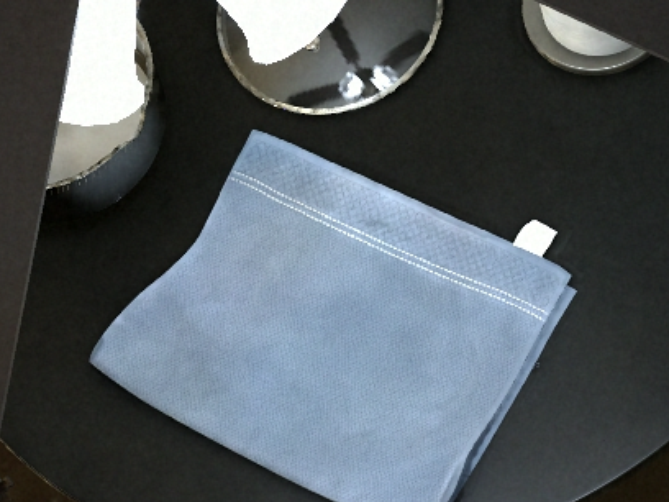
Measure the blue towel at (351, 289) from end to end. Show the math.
Real size ≈ 33.7 cm
Edge pixels: (260, 464), (402, 193)
Apparent size = √((402 − 260)² + (464 − 193)²) = 306 px
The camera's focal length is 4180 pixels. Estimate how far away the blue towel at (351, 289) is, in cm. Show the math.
Distance = focal length × real size ÷ apparent size = 4180 × 33.7 ÷ 306 = 460.3 cm
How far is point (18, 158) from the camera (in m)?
2.905
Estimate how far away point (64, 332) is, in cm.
450.4
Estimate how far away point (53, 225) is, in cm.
455.8
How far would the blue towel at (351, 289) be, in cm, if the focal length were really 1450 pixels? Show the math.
Distance = focal length × real size ÷ apparent size = 1450 × 33.7 ÷ 306 = 159.7 cm
